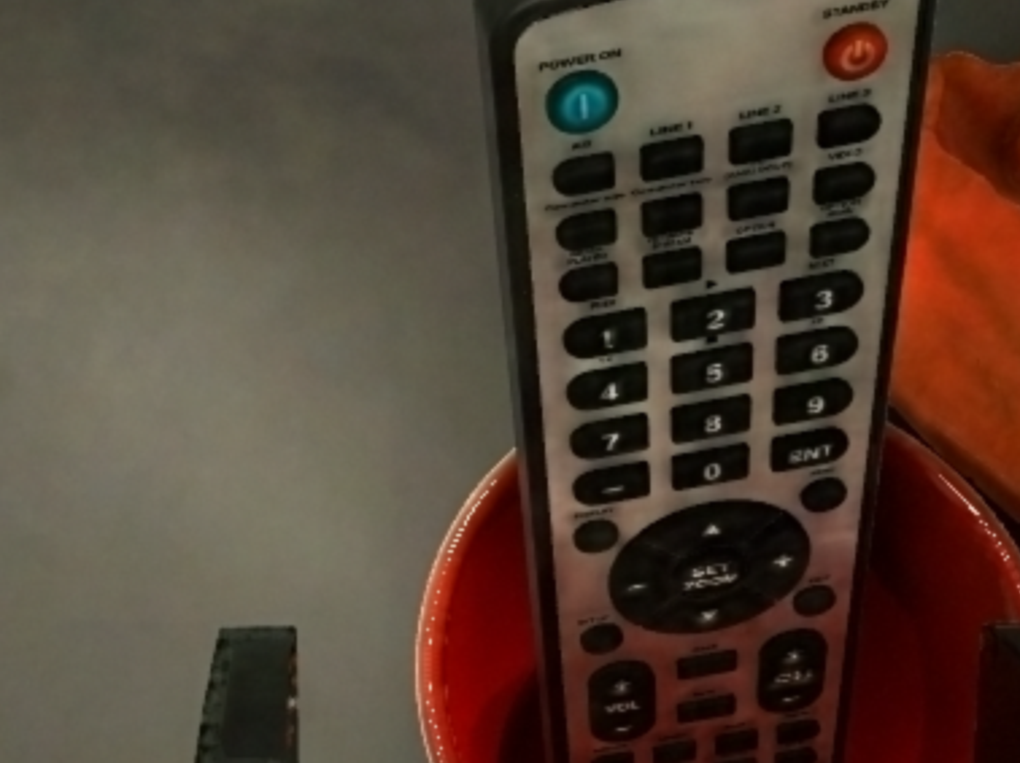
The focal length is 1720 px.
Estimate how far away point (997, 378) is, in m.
0.35
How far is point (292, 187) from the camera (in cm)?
41.1
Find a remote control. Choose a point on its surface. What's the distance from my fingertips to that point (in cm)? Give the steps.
Where the fingertips would meet: at (624, 687), depth ≈ 16.6 cm
Remote control: at (681, 664), depth ≈ 26.8 cm
Ahead = object depth − fingertip depth = 26.8 − 16.6 = 10.2 cm
Right of the fingertips ≈ 2.7 cm
Down from the fingertips ≈ 2.0 cm
Total distance = √(ahead² + right² + down²) = √(10.2² + 2.7² + 2.0²) = 10.7 cm
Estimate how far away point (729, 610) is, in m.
0.26
